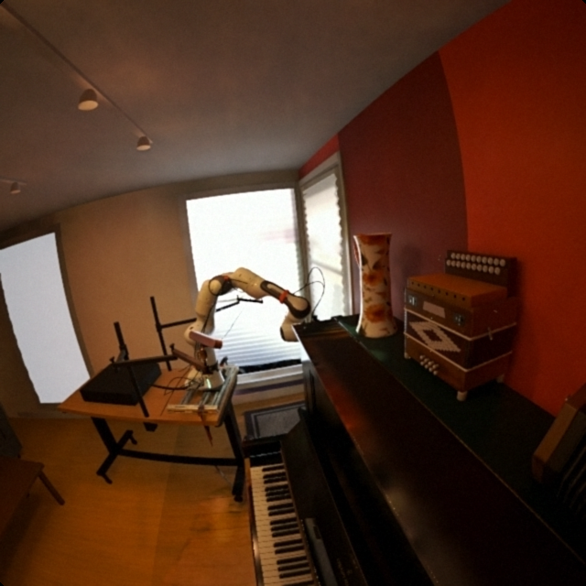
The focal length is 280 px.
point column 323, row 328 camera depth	103.9 centimeters
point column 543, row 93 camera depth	29.7 centimeters
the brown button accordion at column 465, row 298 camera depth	48.1 centimeters
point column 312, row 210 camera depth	209.8 centimeters
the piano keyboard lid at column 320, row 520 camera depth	64.8 centimeters
